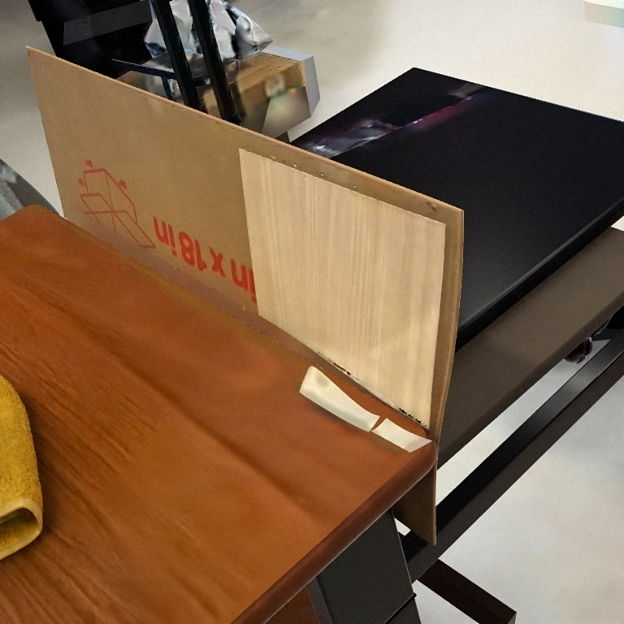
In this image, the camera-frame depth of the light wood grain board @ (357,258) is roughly 66.1 cm.
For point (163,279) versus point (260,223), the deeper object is point (163,279).
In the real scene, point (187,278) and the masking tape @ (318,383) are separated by 23.7 cm, point to point.
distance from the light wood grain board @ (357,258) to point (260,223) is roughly 11.7 cm
